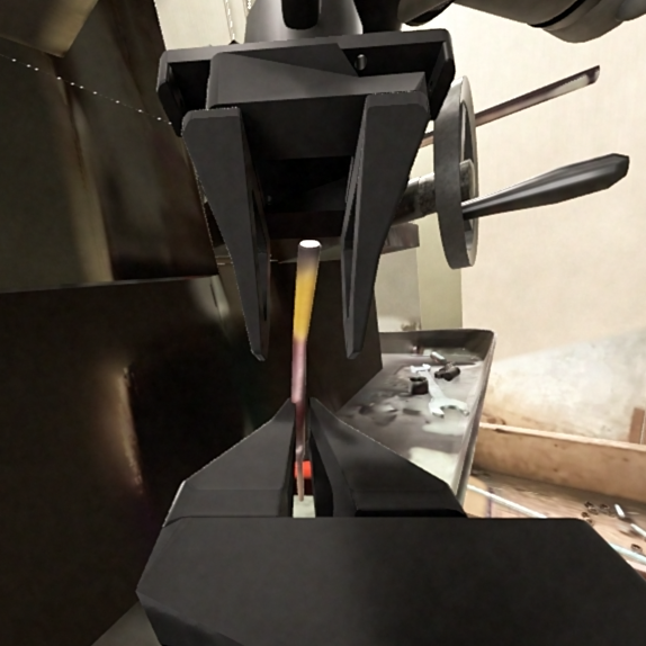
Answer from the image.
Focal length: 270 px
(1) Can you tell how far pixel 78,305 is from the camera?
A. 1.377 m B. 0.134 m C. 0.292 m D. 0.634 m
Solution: B
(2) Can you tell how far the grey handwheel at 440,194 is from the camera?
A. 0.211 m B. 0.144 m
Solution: A
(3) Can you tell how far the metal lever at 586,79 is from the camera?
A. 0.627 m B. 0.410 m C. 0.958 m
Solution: B
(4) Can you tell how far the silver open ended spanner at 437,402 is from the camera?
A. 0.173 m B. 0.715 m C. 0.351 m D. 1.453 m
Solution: C
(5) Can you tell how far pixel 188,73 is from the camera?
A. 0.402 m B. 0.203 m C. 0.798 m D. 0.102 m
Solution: D
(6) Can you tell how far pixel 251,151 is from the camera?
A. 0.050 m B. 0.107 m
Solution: B
